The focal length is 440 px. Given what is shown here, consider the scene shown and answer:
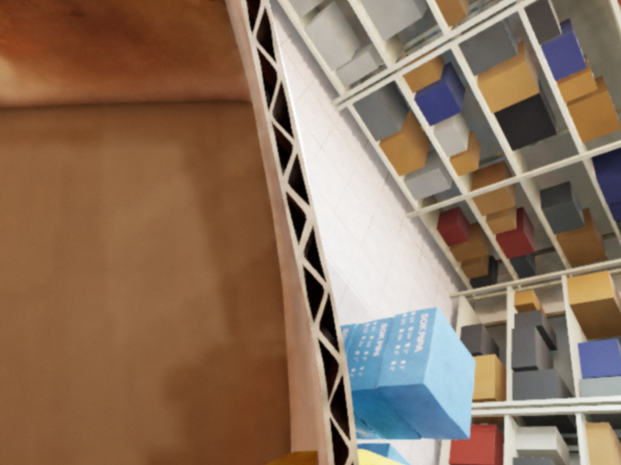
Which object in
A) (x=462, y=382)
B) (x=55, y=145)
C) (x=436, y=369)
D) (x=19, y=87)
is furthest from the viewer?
(x=462, y=382)

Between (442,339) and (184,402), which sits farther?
(442,339)

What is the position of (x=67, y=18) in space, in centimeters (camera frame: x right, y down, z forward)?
(-14.4, -12.7, 26.2)

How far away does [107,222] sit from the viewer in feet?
1.227

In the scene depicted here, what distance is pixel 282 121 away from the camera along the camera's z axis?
0.179ft

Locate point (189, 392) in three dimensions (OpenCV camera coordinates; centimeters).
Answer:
(-9.9, 13.1, 36.1)

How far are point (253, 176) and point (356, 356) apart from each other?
1.269 meters

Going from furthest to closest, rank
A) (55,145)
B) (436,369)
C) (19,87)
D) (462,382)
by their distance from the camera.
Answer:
(462,382)
(436,369)
(55,145)
(19,87)

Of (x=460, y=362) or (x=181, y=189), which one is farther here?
(x=460, y=362)

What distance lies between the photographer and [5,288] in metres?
0.368

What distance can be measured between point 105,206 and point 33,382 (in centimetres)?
15.4

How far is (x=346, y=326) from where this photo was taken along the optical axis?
168.5cm

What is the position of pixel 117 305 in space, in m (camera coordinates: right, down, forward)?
(-0.160, 0.061, 0.367)

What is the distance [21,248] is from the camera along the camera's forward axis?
1.218ft

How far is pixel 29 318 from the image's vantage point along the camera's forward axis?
36.6cm

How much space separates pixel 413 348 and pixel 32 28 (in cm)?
132.0

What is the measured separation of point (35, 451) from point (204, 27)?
1.148 ft

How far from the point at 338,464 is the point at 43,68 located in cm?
36.6

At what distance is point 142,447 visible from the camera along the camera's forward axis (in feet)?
1.170

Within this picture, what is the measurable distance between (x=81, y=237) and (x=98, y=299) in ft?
0.180

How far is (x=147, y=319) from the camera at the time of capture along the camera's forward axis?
1.202 feet

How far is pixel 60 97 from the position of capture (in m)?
0.370

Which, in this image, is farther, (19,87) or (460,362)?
(460,362)
